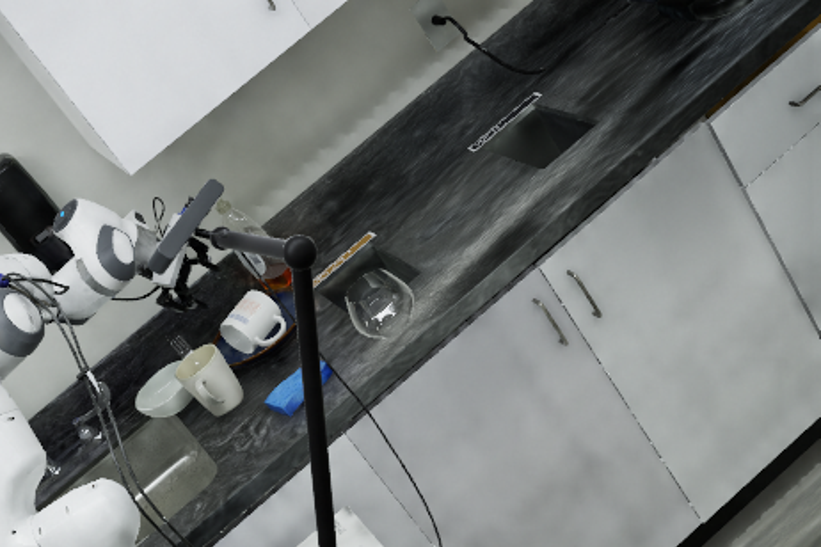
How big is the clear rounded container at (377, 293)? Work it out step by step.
Physical span ≈ 11.3 cm
Edges: (356, 328), (402, 282)
Span in the image = √((402 - 356)² + (328 - 282)²) = 65 px
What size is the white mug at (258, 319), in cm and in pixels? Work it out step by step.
Physical span ≈ 12.1 cm
Edges: (232, 346), (275, 303)
Span in the image = √((275 - 232)² + (346 - 303)²) = 61 px
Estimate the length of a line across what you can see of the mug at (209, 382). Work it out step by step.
Physical span ≈ 8.2 cm
Edges: (195, 395), (229, 366)
Span in the image = √((229 - 195)² + (395 - 366)²) = 45 px
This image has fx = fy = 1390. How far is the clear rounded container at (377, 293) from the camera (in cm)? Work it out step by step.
Depth = focal length × physical span / span in the image = 1390 × 11.3 / 65 = 241.6 cm
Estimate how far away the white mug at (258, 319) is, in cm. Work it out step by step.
Depth = focal length × physical span / span in the image = 1390 × 12.1 / 61 = 275.7 cm
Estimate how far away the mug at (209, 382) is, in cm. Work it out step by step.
Depth = focal length × physical span / span in the image = 1390 × 8.2 / 45 = 253.3 cm
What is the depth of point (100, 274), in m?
2.358
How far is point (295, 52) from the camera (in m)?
2.825
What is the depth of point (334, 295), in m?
2.802
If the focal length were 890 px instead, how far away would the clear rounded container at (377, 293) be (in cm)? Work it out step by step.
Depth = focal length × physical span / span in the image = 890 × 11.3 / 65 = 154.7 cm
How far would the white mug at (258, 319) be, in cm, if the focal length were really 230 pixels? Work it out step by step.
Depth = focal length × physical span / span in the image = 230 × 12.1 / 61 = 45.6 cm
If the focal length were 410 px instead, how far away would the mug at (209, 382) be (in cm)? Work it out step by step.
Depth = focal length × physical span / span in the image = 410 × 8.2 / 45 = 74.7 cm
